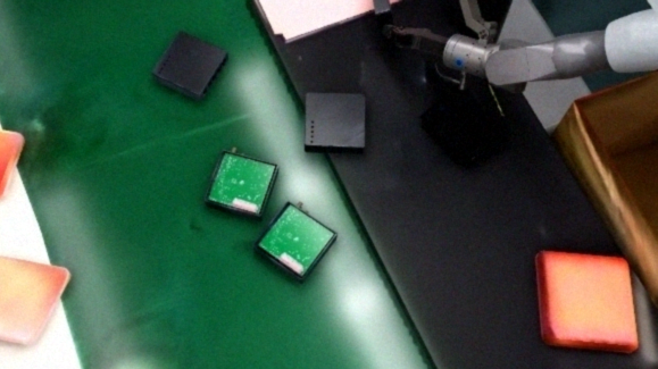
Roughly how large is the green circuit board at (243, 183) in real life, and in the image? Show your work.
Physical size ≈ 9.8 cm
Opposite edges: (217, 175), (266, 190)
Size in the image = √((266 - 217)² + (190 - 175)²) = 51 px
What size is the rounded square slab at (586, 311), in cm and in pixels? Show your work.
Physical size ≈ 16.4 cm
Opposite edges: (586, 254), (586, 348)
Size in the image = 348 - 254 = 94 px
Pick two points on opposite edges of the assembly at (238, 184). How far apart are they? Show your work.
Physical size ≈ 11.9 cm
Opposite edges: (212, 177), (271, 193)
Size in the image = √((271 - 212)² + (193 - 177)²) = 61 px
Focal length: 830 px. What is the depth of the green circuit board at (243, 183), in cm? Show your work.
Depth = focal length × physical size / size in the image = 830 × 9.8 / 51 = 159.5 cm
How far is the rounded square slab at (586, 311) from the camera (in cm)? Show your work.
Depth = focal length × physical size / size in the image = 830 × 16.4 / 94 = 144.8 cm
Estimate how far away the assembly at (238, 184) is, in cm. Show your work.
Depth = focal length × physical size / size in the image = 830 × 11.9 / 61 = 161.9 cm
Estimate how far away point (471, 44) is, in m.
1.380
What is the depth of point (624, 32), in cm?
118.1
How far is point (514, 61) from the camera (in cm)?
130.2
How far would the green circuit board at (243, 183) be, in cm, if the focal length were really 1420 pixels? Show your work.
Depth = focal length × physical size / size in the image = 1420 × 9.8 / 51 = 272.9 cm
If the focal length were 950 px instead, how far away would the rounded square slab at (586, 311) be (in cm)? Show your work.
Depth = focal length × physical size / size in the image = 950 × 16.4 / 94 = 165.7 cm
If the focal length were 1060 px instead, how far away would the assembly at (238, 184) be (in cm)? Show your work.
Depth = focal length × physical size / size in the image = 1060 × 11.9 / 61 = 206.8 cm
